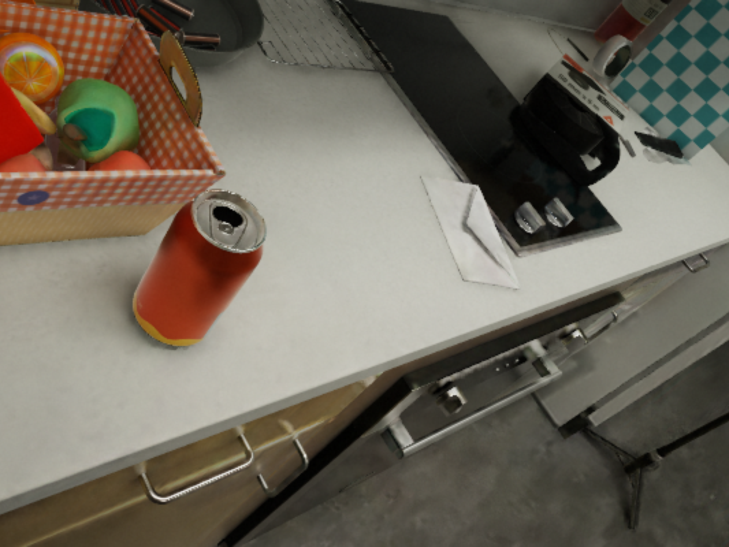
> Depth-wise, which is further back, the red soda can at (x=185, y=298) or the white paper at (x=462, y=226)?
the white paper
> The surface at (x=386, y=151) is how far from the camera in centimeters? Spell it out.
eighty-seven centimetres
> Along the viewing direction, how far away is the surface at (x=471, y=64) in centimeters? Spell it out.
one hundred sixteen centimetres
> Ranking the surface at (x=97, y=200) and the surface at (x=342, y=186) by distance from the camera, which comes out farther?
the surface at (x=342, y=186)
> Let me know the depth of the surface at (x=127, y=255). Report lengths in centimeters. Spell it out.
fifty-six centimetres
